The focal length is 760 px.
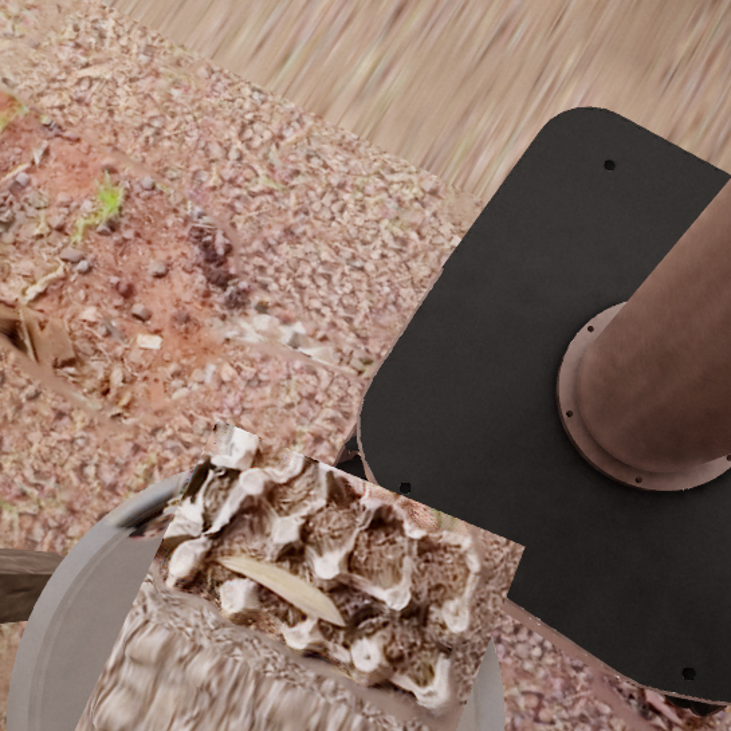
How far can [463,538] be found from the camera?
0.500m

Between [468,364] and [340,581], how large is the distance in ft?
1.081

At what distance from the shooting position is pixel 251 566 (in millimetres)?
500

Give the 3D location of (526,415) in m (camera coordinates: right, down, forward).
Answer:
(0.158, 0.050, 0.745)

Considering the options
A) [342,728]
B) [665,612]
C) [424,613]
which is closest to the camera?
[342,728]

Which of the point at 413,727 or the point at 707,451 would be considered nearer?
the point at 413,727

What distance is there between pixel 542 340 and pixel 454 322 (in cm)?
9.0

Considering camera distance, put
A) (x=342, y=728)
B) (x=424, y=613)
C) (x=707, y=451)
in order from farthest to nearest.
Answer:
(x=707, y=451)
(x=424, y=613)
(x=342, y=728)

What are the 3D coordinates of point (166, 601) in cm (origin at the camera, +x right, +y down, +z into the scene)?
(-13.2, 15.7, 49.3)

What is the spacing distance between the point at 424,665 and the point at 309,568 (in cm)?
9.8

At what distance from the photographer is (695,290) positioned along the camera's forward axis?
1.495 feet

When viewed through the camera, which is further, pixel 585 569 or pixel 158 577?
pixel 585 569

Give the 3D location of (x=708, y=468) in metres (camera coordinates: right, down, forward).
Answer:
(0.323, 0.098, 0.713)

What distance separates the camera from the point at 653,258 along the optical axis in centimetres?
78.6

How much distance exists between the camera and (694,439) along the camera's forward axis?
1.890ft

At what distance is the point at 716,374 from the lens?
0.472m

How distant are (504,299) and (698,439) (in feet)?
0.864

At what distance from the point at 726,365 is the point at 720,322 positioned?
0.034m

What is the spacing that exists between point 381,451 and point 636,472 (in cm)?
24.2

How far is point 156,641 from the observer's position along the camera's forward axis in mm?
480

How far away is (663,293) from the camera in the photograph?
0.508m

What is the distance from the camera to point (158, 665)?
0.483 m

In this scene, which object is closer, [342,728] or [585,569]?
[342,728]
